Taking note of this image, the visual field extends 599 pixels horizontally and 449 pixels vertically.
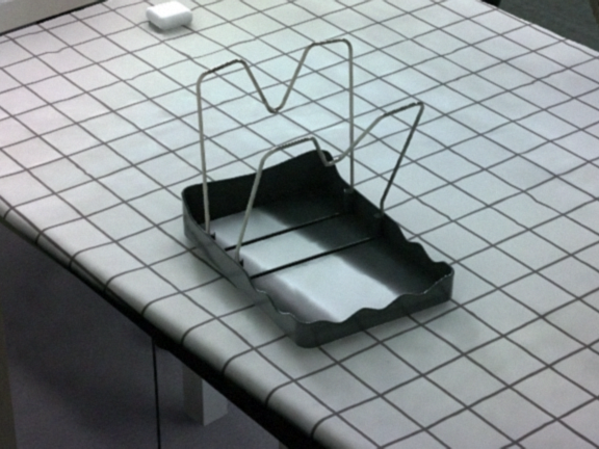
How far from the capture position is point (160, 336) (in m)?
1.26

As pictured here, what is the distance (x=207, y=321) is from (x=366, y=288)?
0.13 m

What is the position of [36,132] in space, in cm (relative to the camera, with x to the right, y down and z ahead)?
(-23.4, -8.2, 150.1)

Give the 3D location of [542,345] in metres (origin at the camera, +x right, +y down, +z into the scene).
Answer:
(0.177, 0.088, 1.225)

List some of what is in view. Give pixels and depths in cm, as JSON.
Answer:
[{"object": "small white block", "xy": [167, 11], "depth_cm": 168.9}, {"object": "black rack", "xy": [315, 230], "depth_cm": 135.5}]

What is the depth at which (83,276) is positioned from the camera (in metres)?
1.32

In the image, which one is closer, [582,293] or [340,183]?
[582,293]

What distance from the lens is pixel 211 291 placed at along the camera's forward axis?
50.55 inches

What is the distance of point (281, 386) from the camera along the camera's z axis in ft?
3.87

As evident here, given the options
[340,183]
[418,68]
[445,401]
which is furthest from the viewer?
[418,68]

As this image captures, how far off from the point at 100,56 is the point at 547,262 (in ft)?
1.76

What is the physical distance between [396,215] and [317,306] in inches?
5.97

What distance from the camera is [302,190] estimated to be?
1405 mm

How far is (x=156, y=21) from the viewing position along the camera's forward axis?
1.69 m

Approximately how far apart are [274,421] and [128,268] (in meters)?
0.20

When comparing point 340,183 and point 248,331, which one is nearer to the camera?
point 248,331

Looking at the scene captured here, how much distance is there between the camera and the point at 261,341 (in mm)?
1225

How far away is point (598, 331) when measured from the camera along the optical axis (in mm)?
1240
